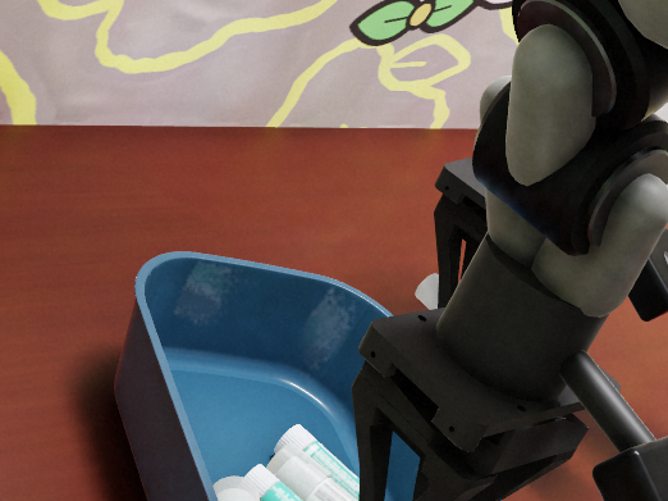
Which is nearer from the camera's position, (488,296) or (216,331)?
(488,296)

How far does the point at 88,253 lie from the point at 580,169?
1.287 feet

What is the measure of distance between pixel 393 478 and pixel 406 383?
0.187 metres

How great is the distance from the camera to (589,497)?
0.902 meters

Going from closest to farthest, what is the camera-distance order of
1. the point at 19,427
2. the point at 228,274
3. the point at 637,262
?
1. the point at 637,262
2. the point at 19,427
3. the point at 228,274

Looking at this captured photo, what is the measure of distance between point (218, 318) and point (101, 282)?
0.074 metres

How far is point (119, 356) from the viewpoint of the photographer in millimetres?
799

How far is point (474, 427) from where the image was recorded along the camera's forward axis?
580 millimetres

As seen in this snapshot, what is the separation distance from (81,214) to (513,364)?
1.181 ft

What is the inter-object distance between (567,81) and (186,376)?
355mm

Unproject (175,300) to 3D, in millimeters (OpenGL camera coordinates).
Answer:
(-80, -25, -793)

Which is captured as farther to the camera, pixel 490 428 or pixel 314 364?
pixel 314 364

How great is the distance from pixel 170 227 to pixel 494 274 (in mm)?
359

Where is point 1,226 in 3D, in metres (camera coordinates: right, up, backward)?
(-0.178, 0.013, -0.840)

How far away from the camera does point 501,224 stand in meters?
0.598

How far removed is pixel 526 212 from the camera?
21.92 inches

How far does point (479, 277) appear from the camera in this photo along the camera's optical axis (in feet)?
1.978

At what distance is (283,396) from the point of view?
833 millimetres

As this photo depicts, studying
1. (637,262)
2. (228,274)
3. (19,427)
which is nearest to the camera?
(637,262)

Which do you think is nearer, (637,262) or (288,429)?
(637,262)

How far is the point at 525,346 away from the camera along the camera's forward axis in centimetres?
59.6

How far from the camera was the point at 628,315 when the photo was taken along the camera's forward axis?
111.1 cm

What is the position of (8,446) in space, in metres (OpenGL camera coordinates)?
(-0.147, -0.088, -0.709)
